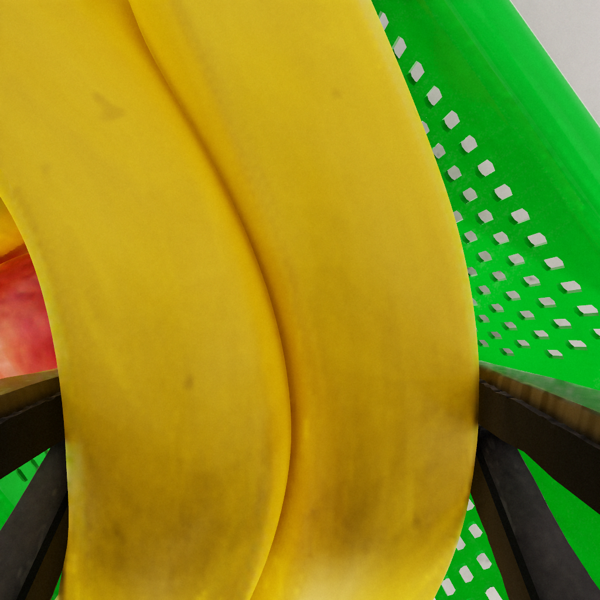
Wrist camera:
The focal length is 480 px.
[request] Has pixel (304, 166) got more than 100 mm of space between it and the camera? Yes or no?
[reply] no
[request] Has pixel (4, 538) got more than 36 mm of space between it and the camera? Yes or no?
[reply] yes
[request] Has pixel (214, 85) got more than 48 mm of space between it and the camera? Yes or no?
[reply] yes
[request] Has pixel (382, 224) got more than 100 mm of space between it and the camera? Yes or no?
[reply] no
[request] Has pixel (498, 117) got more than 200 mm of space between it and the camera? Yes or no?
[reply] no
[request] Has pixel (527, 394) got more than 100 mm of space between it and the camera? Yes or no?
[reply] no
